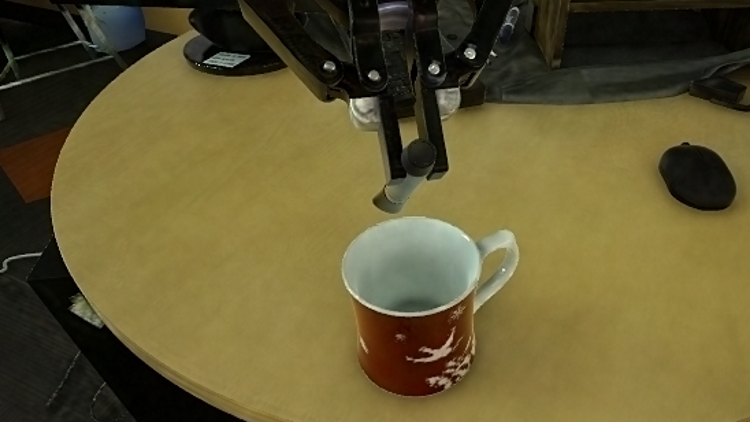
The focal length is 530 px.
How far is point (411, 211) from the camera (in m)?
0.533
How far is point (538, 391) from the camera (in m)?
0.380
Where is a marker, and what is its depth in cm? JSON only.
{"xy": [422, 162], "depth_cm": 21.9}
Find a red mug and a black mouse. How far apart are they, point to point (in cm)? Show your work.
Red mug: pixel (435, 284), depth ≈ 41.5 cm
Black mouse: pixel (680, 171), depth ≈ 54.0 cm
Gap in the image plane ≈ 27.1 cm
Depth gap = 54.0 - 41.5 = 12.5 cm
Total distance = sqrt(gap in the image plane^2 + depth gap^2) = sqrt(27.1^2 + 12.5^2) = 29.8 cm
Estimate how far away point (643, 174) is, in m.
0.577
